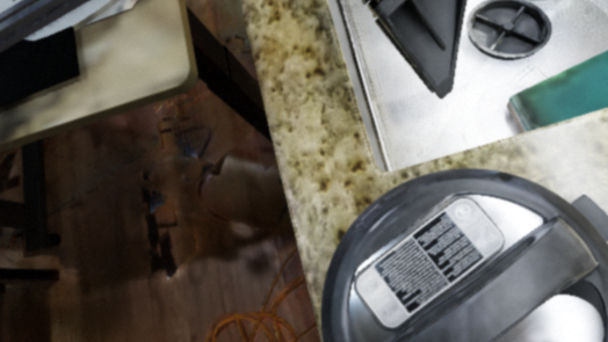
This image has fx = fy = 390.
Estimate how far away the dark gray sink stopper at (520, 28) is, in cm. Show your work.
True size ≈ 10.0 cm
Opposite edges: (466, 28), (552, 28)
Apparent size = 552 − 466 = 86 px
Distance = focal length × true size / apparent size = 390 × 10.0 / 86 = 45.3 cm
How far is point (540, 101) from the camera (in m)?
0.46
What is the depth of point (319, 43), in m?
0.39
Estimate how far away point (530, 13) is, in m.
0.49
